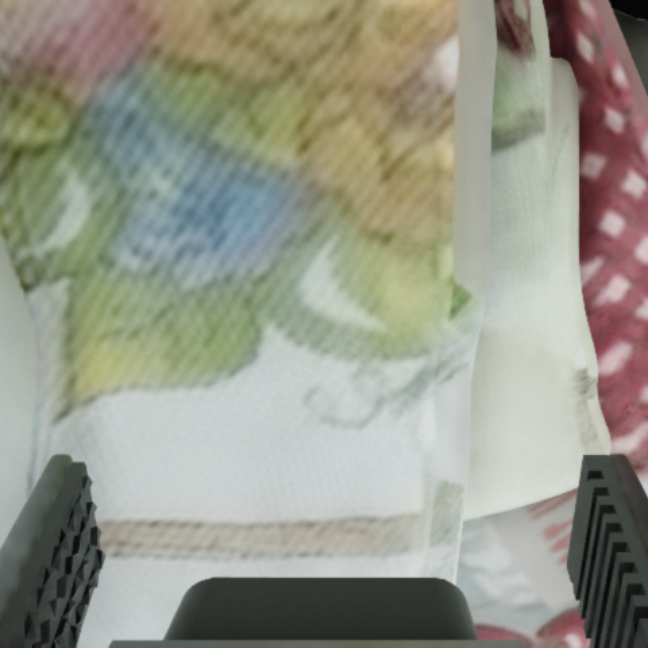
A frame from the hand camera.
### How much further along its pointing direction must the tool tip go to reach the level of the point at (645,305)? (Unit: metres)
The point at (645,305): 0.061m.

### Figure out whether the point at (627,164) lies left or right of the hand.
My answer: right.

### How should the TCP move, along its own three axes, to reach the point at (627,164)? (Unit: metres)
Go 0.057m to the right, 0.040m up and 0.058m forward.

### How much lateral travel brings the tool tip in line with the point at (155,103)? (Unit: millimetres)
Looks like 28mm to the left.

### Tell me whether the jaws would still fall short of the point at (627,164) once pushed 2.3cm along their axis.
Yep

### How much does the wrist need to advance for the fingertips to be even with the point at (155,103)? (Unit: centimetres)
2.0cm.

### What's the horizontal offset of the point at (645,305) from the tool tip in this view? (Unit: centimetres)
About 6.7cm to the right.

